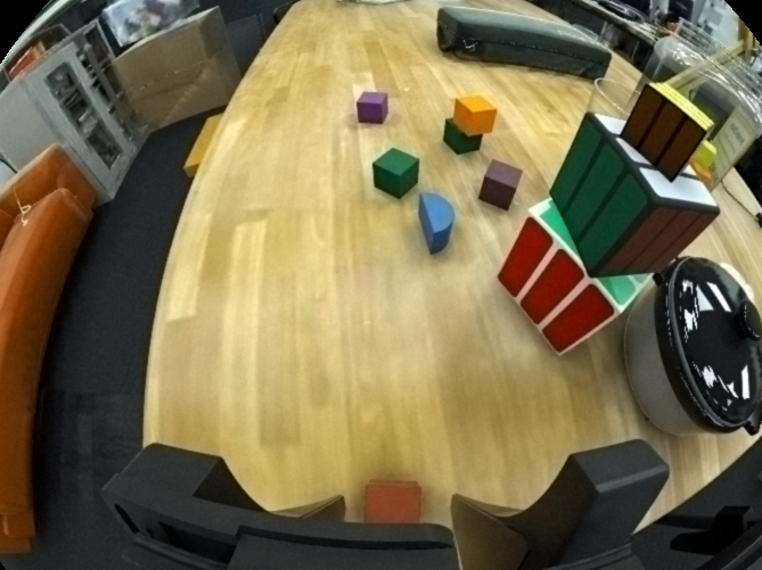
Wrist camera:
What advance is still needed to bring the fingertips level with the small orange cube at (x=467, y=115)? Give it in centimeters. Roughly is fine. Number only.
15
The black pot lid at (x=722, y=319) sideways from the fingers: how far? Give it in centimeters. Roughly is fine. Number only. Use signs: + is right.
19
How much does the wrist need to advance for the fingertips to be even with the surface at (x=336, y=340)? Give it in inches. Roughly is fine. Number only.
3
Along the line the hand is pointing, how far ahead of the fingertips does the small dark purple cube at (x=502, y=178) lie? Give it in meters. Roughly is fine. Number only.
0.13
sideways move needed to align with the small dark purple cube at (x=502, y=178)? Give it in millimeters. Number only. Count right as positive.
77
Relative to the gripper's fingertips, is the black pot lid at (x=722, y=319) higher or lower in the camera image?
higher
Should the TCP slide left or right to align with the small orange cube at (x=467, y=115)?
right
